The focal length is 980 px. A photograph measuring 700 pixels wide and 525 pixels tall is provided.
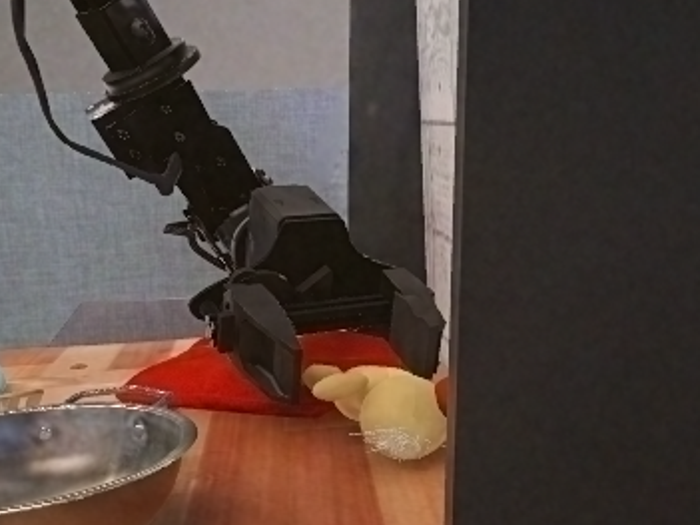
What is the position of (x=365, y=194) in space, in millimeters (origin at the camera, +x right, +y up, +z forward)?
(9, 35, 514)

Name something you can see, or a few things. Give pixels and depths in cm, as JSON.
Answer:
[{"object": "yellow plush toy", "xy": [407, 408], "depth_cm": 33.7}]

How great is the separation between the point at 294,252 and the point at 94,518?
17.5 cm

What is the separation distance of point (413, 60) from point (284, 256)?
148 mm

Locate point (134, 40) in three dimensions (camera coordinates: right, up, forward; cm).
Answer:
(-9.5, 9.9, 45.8)

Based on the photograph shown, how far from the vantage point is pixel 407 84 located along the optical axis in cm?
50.5

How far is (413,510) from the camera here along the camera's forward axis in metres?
0.30

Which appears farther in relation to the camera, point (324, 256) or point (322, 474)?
point (324, 256)

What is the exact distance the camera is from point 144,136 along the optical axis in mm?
472

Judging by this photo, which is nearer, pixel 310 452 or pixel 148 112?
pixel 310 452

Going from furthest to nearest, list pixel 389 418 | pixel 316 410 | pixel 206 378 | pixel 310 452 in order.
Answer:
pixel 206 378 → pixel 316 410 → pixel 310 452 → pixel 389 418

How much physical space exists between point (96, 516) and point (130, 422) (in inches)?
2.78

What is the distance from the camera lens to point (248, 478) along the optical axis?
339mm

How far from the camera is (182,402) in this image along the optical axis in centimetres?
42.5

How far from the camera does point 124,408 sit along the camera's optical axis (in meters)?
0.33

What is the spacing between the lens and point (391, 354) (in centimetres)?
47.2

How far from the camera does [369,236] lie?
1.693ft
